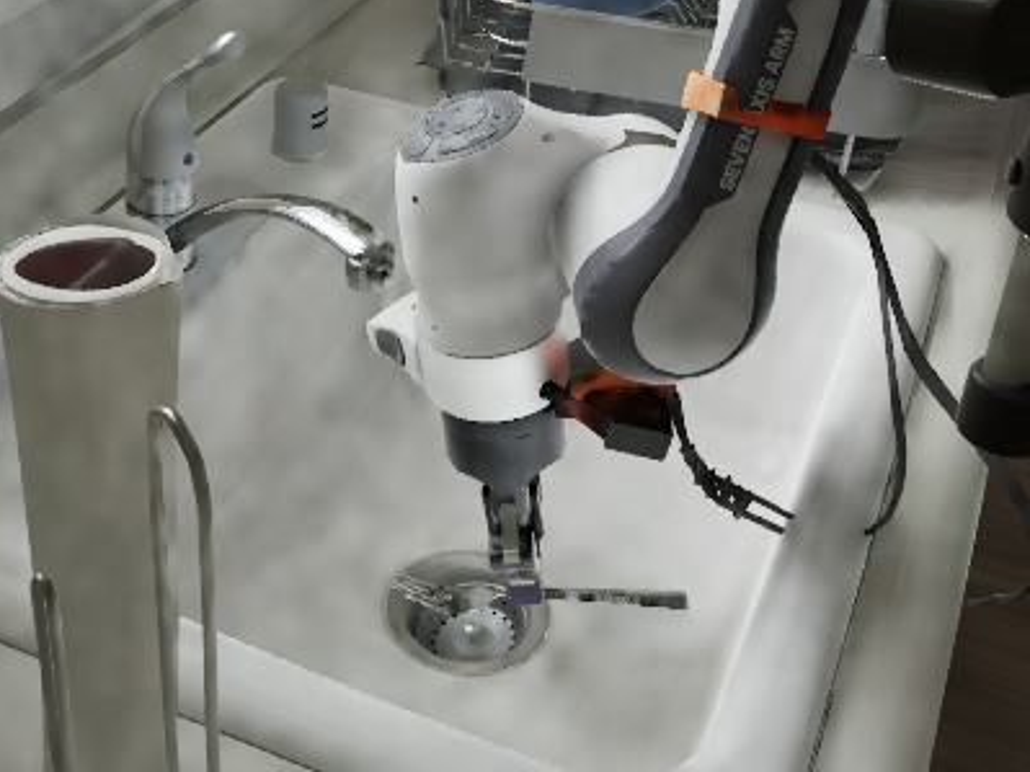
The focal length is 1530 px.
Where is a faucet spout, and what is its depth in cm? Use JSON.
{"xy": [308, 213], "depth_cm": 81.2}
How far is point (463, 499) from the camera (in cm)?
114.3
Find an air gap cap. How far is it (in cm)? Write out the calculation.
Position in the image: (303, 130)
Edges: (300, 78), (300, 162)
Span in the image = 162 − 78 = 84 px
Real span ≈ 6.3 cm
Distance = focal length × real span / span in the image = 1530 × 6.3 / 84 = 114.8 cm
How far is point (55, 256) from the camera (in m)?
0.546
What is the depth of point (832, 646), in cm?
76.3
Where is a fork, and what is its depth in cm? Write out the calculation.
Position in the image: (481, 597)
Edges: (387, 585), (490, 604)
Span in the image = √((490 − 387)² + (604 − 585)²) = 105 px
Real span ≈ 7.0 cm
Distance = focal length × real span / span in the image = 1530 × 7.0 / 105 = 102.0 cm
